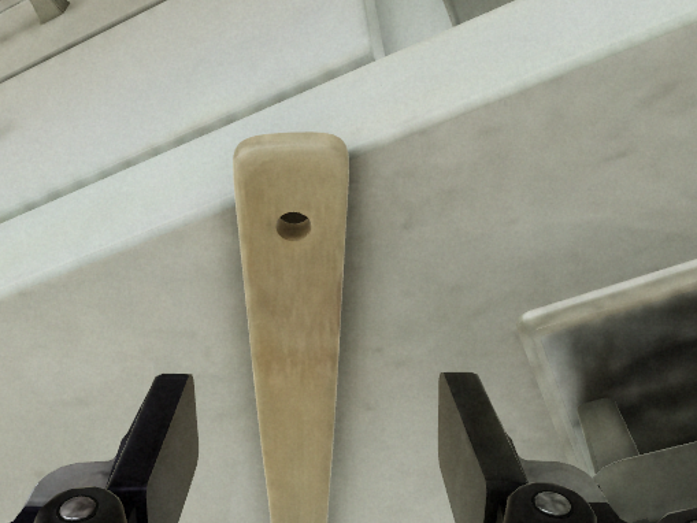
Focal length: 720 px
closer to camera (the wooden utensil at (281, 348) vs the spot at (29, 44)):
wooden utensil at (281, 348)
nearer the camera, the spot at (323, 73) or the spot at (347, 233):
spot at (347, 233)
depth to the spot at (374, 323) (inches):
8
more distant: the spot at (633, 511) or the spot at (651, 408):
spot at (651, 408)
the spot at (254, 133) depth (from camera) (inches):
7
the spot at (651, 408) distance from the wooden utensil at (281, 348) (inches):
4
